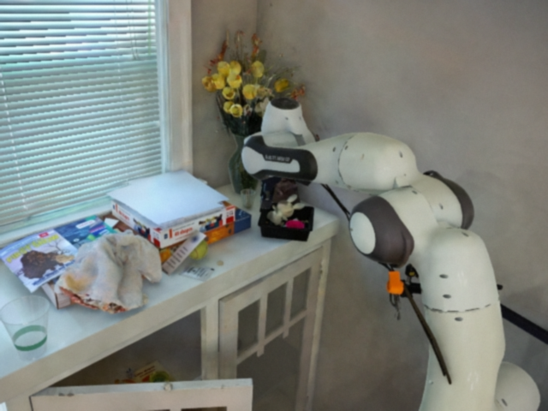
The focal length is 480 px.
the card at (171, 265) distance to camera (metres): 1.32
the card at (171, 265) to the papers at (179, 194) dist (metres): 0.26
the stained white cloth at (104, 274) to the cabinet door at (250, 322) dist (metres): 0.57
